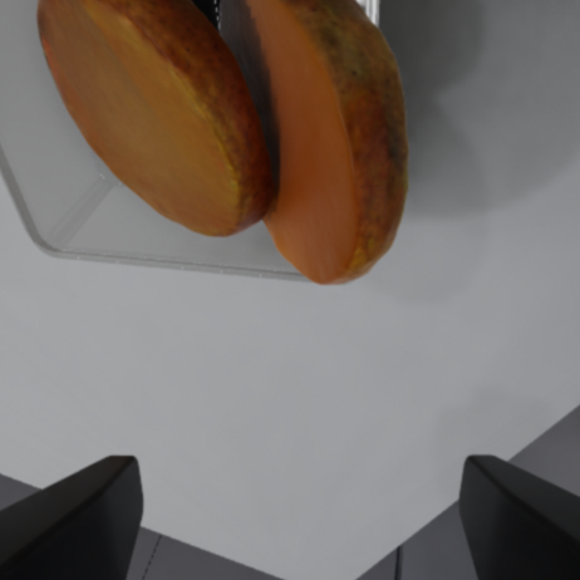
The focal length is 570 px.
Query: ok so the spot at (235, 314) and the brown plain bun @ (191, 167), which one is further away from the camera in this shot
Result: The spot at (235, 314).
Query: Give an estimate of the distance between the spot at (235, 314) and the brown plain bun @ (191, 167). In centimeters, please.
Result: 12.5 centimeters.
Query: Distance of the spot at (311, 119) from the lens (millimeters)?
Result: 152 millimeters.
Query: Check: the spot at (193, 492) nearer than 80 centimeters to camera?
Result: Yes.
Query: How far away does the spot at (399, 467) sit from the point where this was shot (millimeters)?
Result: 360 millimeters.
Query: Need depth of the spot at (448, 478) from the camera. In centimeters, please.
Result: 35.6 centimeters.
